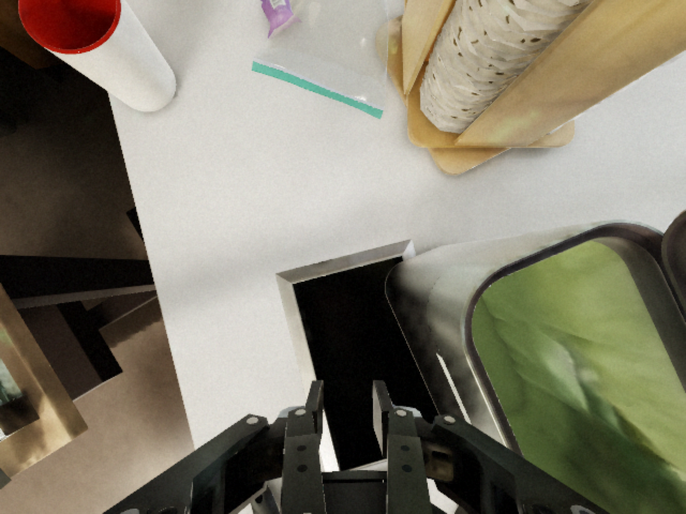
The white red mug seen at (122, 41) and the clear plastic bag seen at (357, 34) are 24.7 cm apart.
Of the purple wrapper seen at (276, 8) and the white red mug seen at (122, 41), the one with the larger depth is the purple wrapper.
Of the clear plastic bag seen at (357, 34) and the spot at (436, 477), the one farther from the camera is the clear plastic bag seen at (357, 34).
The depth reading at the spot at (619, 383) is 20.9 cm.
